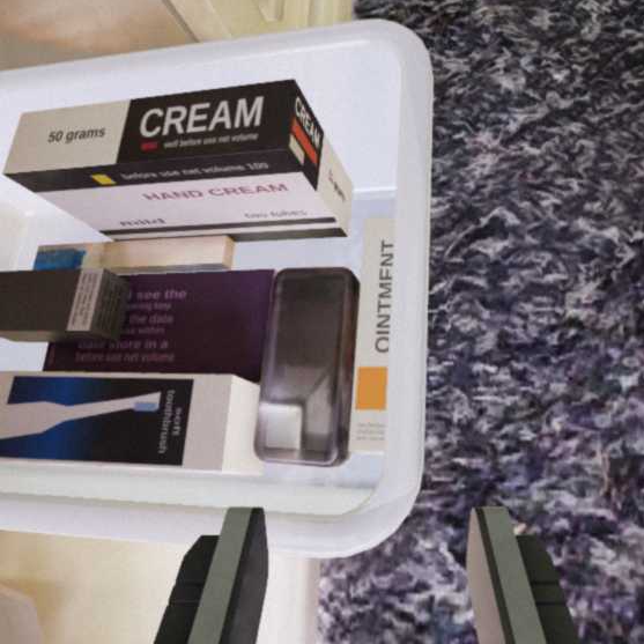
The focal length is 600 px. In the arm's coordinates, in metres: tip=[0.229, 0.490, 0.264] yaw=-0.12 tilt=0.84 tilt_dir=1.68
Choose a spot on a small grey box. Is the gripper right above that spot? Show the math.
Small grey box: pixel (103, 306)
Going straight down, the gripper lands at: (473, 523)
Offset right in the image ≈ -0.186 m
Offset up in the image ≈ 0.114 m
Image right, in the arm's axes = (cos(yaw), sin(yaw)) = (cos(-0.12), sin(-0.12)) = (0.993, -0.120)
Image up, in the arm's axes = (-sin(yaw), cos(yaw)) = (0.120, 0.993)
Move = offset right × image right + offset up × image up = -0.186 × (0.993, -0.120) + 0.114 × (0.120, 0.993) = (-0.171, 0.136) m
Target = tip + move = (0.229, 0.490) + (-0.171, 0.136) = (0.058, 0.626) m
Length of the move = √((-0.171)² + 0.136²) = 0.218 m
Lined up (within 0.02 m)? 0.218 ≥ 0.02, so no
